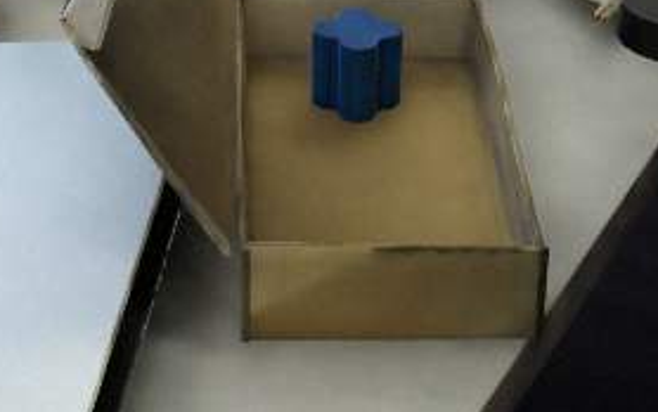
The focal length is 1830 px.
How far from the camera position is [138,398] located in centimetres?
70.4

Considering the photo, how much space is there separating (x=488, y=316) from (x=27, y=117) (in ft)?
0.746

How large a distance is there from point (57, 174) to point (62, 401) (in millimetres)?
155

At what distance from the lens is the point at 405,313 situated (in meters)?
0.731

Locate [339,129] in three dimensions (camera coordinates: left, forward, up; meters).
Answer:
(-0.005, 0.871, 0.037)

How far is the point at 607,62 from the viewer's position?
0.939m

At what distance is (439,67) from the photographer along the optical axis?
3.034ft

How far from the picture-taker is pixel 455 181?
83.4cm

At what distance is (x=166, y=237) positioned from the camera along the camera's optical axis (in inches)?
30.48

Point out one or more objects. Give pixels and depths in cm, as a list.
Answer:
- open cardboard box [339, 216]: 80.7 cm

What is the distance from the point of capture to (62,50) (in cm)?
86.1

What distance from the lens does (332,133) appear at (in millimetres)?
867

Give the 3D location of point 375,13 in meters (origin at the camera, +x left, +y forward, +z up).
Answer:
(-0.023, 0.918, 0.097)
